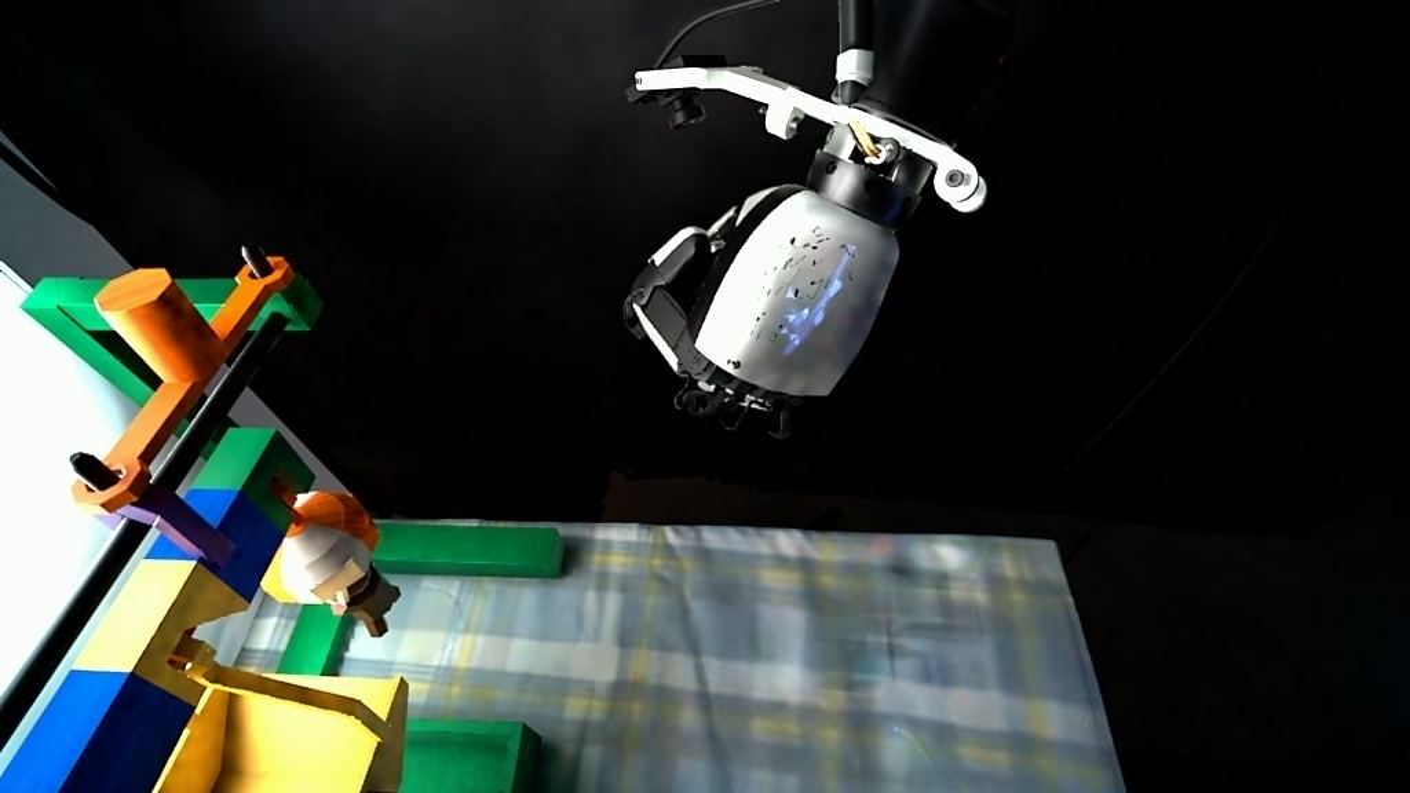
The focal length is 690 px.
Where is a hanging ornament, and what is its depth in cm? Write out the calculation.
Location: (339, 538)
Endpoints: (324, 602), (341, 493)
Size in pixels = √((341 - 324)² + (602 - 493)²) = 110 px
True size ≈ 4.3 cm
Distance = focal length · true size / size in pixels = 690 · 4.3 / 110 = 27.0 cm
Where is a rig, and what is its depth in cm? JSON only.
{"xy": [404, 547], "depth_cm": 44.2}
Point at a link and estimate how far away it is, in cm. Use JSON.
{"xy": [189, 349], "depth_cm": 20.8}
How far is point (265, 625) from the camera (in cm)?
44.0
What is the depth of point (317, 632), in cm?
42.4
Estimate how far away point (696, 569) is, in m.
0.448
